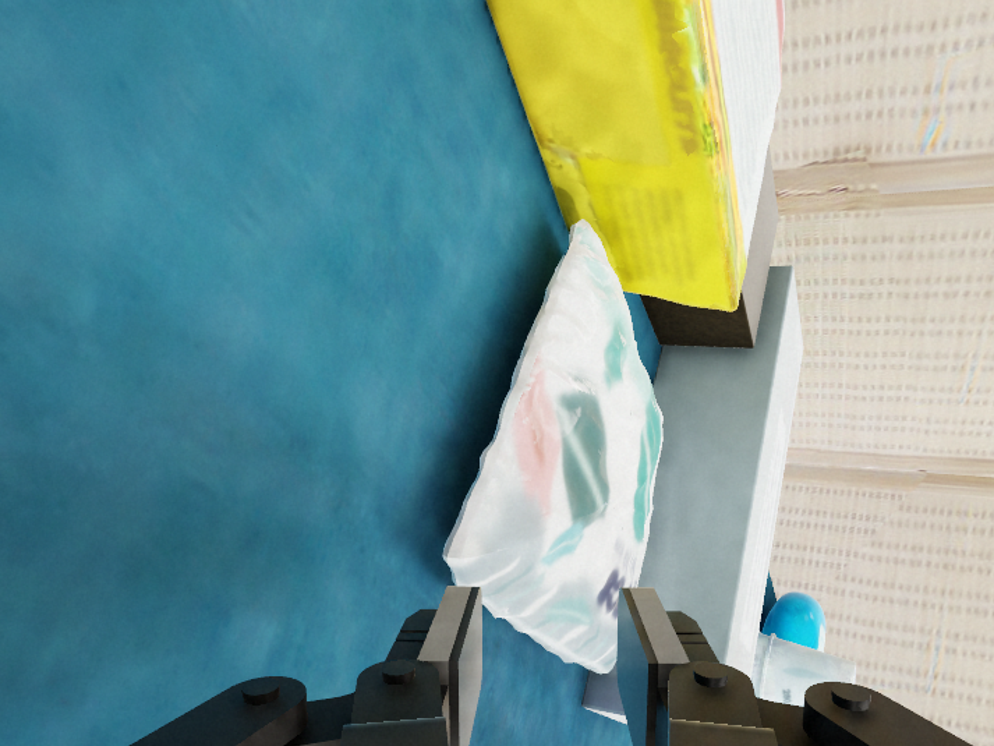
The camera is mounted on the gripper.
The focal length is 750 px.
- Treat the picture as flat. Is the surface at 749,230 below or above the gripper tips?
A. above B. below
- A
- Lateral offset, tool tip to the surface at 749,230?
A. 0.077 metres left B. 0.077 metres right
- B
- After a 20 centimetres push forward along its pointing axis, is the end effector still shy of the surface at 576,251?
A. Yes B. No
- B
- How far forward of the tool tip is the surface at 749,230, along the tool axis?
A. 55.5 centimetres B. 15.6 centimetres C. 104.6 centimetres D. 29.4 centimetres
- B
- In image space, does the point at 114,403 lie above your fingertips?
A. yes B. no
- A
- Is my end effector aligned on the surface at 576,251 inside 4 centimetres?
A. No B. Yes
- A
